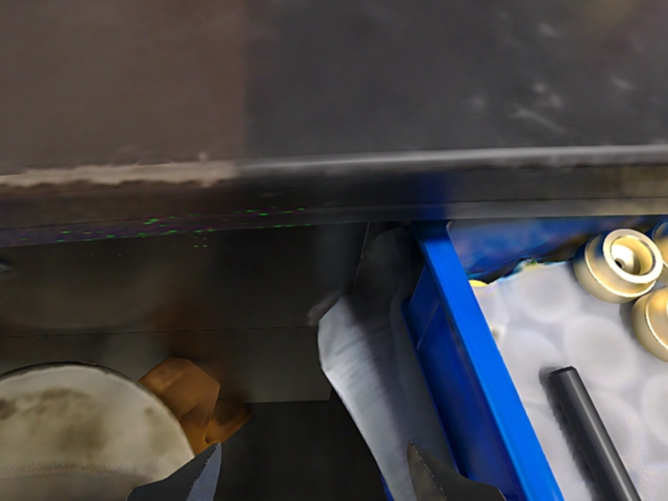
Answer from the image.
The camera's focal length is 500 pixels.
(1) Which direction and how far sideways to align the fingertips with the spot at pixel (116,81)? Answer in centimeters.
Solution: 8.1 centimeters to the left
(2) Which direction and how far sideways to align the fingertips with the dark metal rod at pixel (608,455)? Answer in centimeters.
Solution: 14.2 centimeters to the right
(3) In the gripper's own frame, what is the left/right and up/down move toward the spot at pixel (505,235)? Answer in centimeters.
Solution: 10.9 centimeters to the right, 4.9 centimeters up
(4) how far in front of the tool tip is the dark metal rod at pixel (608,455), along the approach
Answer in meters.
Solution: 0.100 meters
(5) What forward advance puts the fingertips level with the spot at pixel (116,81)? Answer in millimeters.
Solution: 64 millimeters
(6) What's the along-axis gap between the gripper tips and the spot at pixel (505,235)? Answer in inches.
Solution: 5.5 inches
